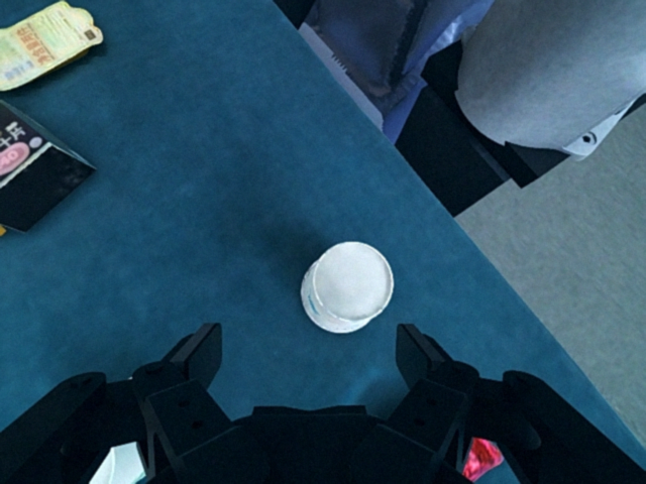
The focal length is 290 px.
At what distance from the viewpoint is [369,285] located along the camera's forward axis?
19.1 cm

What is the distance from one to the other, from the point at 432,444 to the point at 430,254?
0.771ft

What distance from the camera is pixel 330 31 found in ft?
1.65

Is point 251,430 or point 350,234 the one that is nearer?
point 251,430

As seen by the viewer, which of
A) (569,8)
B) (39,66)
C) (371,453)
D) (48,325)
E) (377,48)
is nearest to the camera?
(371,453)

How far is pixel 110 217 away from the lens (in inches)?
10.81

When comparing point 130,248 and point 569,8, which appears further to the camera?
point 130,248

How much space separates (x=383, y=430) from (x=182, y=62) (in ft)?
1.30

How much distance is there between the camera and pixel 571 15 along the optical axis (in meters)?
0.20

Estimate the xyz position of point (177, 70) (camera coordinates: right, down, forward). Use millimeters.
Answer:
(-162, -191, 320)

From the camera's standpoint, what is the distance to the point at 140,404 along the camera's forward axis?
0.08 metres

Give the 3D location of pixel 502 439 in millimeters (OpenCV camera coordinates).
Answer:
(56, 62, 90)

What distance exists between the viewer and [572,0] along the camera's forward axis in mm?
194

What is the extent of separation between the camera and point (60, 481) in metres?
0.07

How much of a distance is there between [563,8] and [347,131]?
183 millimetres

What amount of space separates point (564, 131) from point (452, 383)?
0.29m

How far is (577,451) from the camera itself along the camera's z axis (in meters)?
0.07
